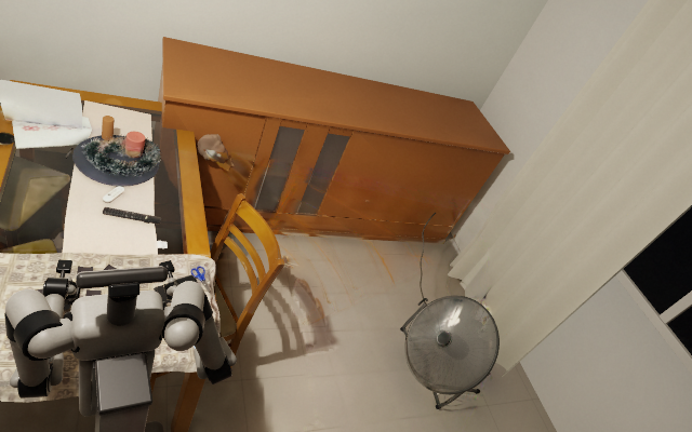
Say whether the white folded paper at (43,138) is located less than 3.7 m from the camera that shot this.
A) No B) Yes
B
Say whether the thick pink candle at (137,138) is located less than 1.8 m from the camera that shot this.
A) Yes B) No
B
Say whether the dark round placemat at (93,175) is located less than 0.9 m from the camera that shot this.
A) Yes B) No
B
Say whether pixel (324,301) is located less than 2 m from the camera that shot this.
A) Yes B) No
B
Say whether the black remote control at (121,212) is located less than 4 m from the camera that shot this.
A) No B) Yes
B
